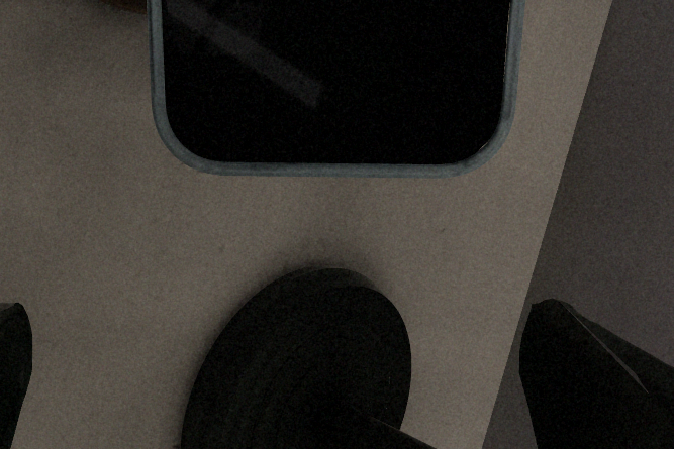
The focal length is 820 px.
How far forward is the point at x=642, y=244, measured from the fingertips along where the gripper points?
215 millimeters.
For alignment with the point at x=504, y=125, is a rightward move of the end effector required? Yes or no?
Yes.
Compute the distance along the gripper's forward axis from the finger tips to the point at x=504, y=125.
42 millimeters.
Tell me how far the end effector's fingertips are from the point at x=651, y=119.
417 millimeters.
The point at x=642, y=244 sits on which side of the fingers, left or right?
Right.
